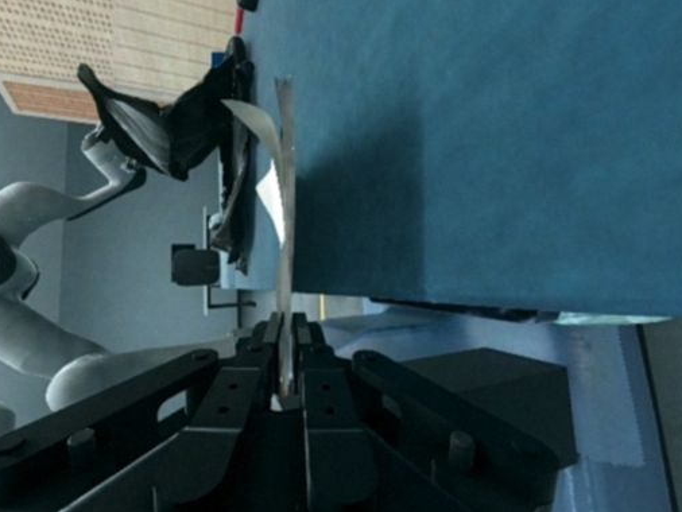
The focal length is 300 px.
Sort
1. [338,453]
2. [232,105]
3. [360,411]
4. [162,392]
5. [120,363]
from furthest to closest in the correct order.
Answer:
1. [120,363]
2. [232,105]
3. [360,411]
4. [162,392]
5. [338,453]

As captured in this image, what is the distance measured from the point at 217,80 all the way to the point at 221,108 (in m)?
0.095

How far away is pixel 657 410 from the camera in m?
0.605

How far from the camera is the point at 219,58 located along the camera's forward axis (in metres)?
0.687

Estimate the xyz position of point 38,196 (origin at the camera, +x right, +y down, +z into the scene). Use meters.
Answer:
(-0.749, -0.149, 0.619)

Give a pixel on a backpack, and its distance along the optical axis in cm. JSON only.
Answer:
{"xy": [127, 117], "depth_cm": 48.2}

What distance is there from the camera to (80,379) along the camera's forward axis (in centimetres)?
54.9

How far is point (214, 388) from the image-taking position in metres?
0.075

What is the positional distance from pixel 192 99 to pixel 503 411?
0.686 meters

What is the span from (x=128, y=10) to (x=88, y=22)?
136 mm

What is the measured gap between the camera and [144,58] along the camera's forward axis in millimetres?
922

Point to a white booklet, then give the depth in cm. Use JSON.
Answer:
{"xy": [266, 189], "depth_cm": 30.7}

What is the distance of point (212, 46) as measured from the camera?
949 millimetres

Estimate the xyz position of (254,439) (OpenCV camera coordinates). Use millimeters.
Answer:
(-22, 42, 69)

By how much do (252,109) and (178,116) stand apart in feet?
1.485

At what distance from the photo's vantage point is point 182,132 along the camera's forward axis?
513mm

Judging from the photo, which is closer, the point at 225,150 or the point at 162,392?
the point at 162,392

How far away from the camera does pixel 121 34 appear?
84.1 cm

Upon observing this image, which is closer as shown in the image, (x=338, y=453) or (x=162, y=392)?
(x=338, y=453)
